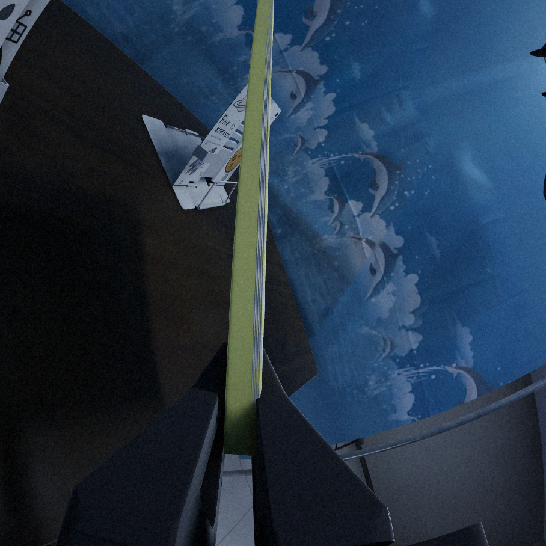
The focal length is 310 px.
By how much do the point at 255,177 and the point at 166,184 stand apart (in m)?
0.35

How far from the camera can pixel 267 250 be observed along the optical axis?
2.382 ft

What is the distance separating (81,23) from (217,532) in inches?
68.07

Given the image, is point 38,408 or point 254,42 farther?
point 38,408

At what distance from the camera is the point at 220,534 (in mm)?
1051

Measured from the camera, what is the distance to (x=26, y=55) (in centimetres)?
18.7

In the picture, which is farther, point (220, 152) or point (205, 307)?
point (220, 152)

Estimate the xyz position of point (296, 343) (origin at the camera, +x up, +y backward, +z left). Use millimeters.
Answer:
(-153, -658, -51)

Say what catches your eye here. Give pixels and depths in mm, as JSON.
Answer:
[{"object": "yellow book", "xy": [245, 359], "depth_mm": 73}, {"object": "white reading stand", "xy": [179, 161], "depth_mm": 451}]

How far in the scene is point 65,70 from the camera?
9.66 inches

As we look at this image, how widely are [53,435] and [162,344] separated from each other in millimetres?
144

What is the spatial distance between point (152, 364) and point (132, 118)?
32.7 centimetres

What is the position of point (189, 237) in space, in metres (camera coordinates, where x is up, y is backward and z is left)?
(0.048, -0.402, 0.112)

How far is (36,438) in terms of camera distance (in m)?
0.13

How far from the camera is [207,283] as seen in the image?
40.3 centimetres

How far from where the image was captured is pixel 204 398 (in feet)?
0.23

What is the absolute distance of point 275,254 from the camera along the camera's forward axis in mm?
779

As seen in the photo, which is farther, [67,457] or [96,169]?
[96,169]
